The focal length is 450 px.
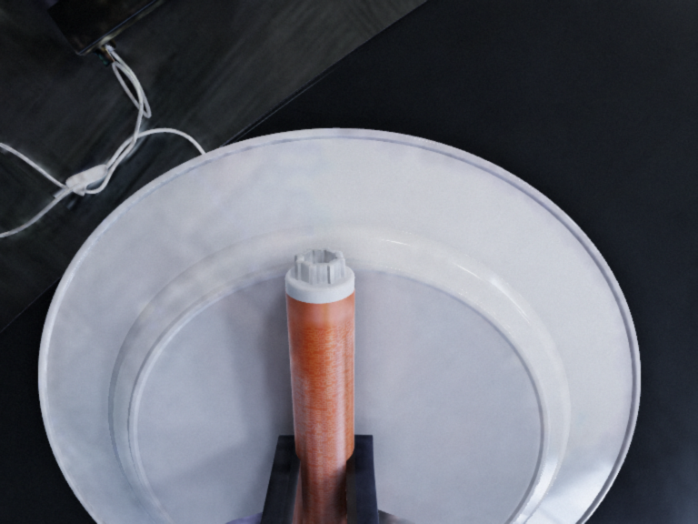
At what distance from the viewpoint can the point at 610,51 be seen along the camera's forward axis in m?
0.110

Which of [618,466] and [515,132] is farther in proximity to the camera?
[618,466]

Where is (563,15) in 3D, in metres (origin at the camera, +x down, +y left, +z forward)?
(-0.059, -0.051, 0.107)

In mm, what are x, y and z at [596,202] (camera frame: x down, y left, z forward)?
(-16, -68, 123)

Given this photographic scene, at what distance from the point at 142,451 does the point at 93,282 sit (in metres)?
0.054

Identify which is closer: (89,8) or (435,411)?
(435,411)

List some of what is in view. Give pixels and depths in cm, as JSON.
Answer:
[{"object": "orange marker", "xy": [324, 276], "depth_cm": 9.8}]

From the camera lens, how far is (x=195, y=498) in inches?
5.70

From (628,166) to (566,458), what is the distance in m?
0.092

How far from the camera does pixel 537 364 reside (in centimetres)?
12.8

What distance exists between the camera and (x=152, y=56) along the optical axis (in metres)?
0.764

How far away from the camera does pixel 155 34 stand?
752 millimetres

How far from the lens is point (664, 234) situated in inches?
4.97

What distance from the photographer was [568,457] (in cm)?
14.5

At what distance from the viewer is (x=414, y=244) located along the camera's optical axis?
4.62 inches

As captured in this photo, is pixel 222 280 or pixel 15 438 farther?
pixel 15 438

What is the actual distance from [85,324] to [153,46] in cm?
77.6
